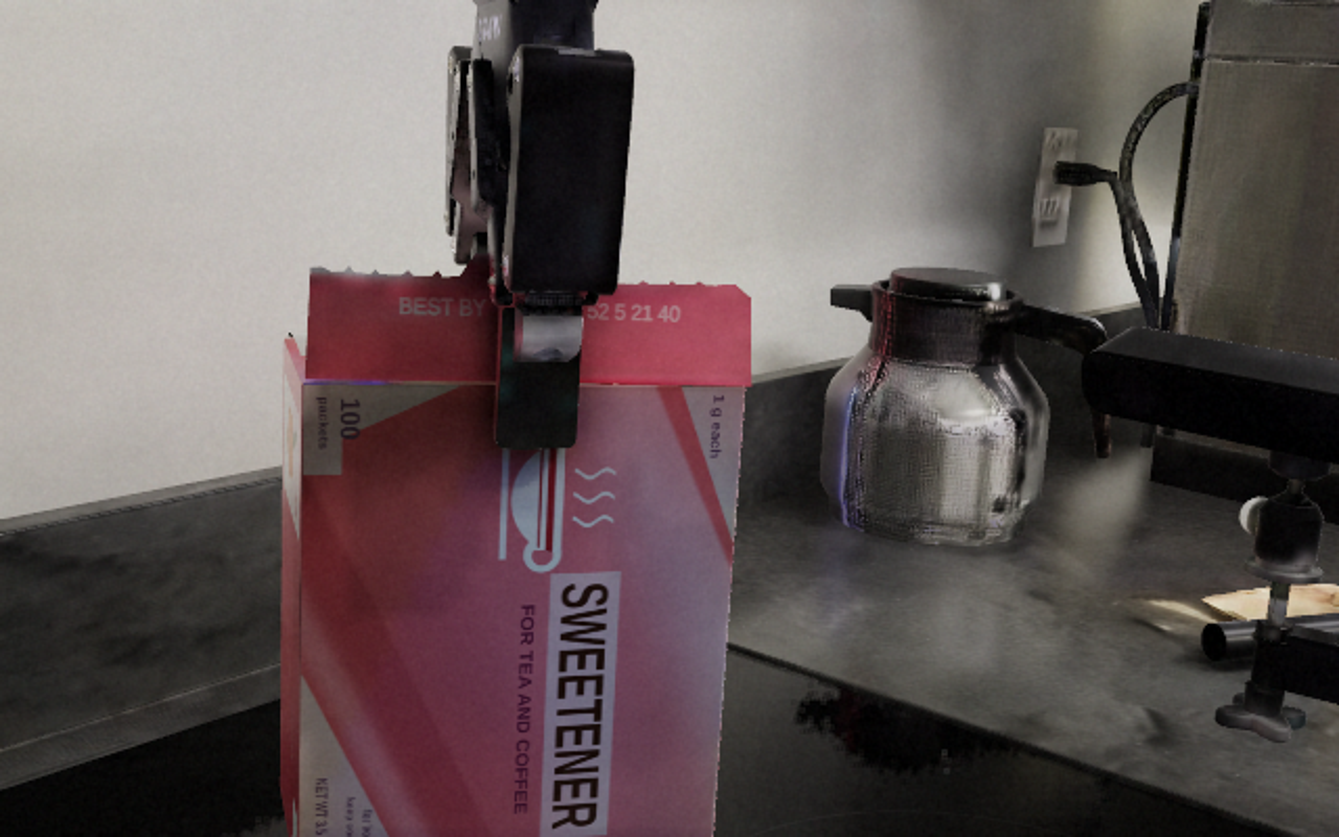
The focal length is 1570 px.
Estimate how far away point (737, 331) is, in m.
0.44
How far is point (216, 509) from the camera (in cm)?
76.3
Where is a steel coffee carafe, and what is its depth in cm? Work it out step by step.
Pixel: (925, 379)
Edges: (954, 546), (971, 270)
Size in pixels = √((971 - 954)² + (546 - 270)²) = 277 px
Actual size ≈ 18.9 cm
Depth = focal length · actual size / size in pixels = 1570 · 18.9 / 277 = 107.1 cm
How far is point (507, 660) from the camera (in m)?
0.44
